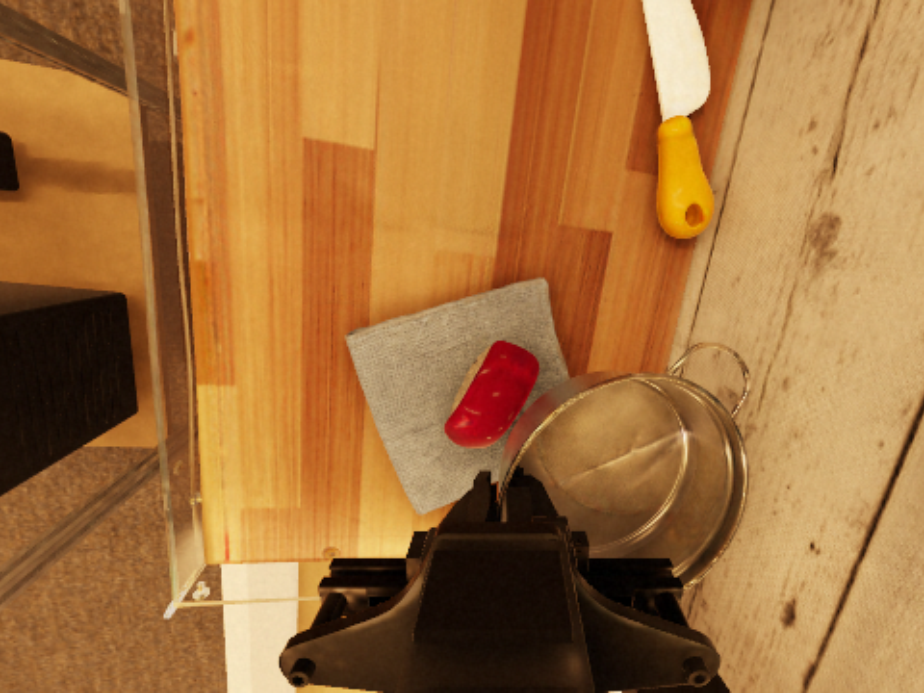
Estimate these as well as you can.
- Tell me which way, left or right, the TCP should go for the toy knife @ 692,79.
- right
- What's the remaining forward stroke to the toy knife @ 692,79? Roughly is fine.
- 8 centimeters
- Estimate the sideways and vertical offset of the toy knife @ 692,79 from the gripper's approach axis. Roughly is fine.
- right 9 centimeters; up 16 centimeters
